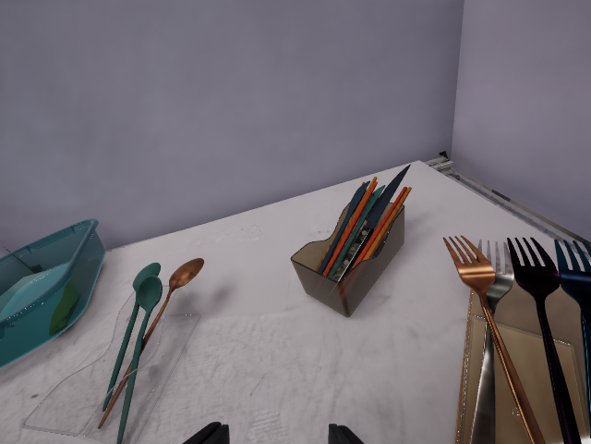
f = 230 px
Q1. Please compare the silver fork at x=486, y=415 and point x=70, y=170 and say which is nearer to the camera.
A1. The silver fork at x=486, y=415.

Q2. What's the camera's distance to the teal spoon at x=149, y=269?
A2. 343 mm.

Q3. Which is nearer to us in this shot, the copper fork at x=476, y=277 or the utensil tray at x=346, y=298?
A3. The copper fork.

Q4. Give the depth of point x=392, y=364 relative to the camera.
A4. 229 mm.

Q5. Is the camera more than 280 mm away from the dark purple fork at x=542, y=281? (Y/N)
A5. N.

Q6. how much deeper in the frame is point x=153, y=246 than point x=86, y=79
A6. 129 mm.

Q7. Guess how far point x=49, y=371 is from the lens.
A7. 346 mm.

